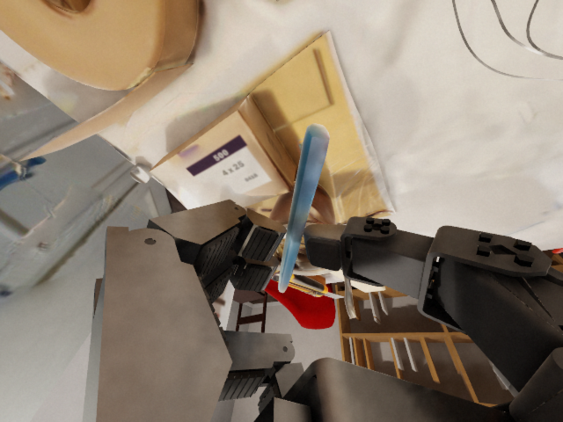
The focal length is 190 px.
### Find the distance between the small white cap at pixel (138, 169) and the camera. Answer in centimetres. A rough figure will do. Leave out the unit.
25

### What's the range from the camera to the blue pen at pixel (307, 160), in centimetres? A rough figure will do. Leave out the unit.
7

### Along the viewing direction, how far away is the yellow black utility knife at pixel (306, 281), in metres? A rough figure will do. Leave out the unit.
0.39

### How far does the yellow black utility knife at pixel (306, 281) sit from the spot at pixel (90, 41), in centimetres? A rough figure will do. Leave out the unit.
41

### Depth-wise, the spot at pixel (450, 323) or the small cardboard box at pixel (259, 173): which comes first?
spot at pixel (450, 323)

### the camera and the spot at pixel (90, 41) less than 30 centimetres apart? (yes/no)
yes

